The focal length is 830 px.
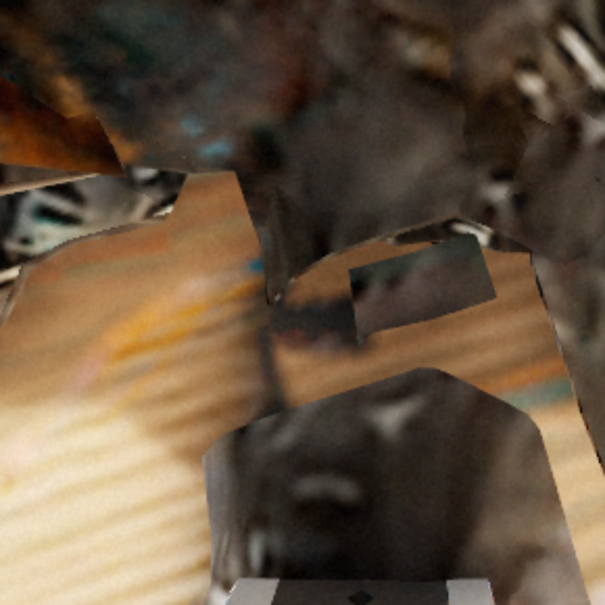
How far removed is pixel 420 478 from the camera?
0.329 feet

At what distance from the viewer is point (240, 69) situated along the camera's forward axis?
98mm

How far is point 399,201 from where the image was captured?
11.0 cm

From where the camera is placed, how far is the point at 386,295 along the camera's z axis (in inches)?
4.80

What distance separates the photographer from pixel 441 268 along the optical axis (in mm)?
120

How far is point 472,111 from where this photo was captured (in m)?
0.110

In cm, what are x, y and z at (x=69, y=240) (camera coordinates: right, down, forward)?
(-3.5, -1.0, 13.2)

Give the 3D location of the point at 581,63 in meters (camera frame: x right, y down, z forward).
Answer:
(0.039, -0.033, 0.108)

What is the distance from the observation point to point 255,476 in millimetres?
107

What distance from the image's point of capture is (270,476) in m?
0.106

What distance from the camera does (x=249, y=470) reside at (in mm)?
107
